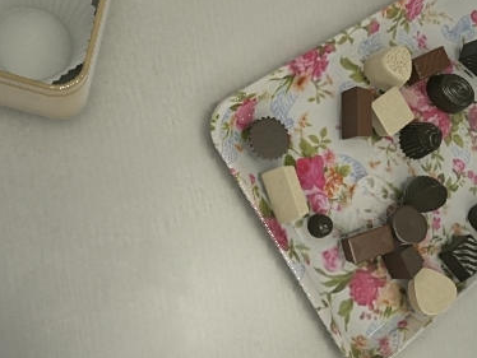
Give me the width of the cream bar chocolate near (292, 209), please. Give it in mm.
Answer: 22 mm
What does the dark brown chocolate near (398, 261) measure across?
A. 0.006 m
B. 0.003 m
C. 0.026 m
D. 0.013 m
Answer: C.
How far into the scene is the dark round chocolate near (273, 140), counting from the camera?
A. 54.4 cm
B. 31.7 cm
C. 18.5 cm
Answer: B.
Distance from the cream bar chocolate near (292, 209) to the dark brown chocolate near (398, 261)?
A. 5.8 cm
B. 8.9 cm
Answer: B.
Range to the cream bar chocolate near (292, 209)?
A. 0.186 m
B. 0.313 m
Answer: B.
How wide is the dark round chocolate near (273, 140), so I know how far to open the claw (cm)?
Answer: 2.8 cm
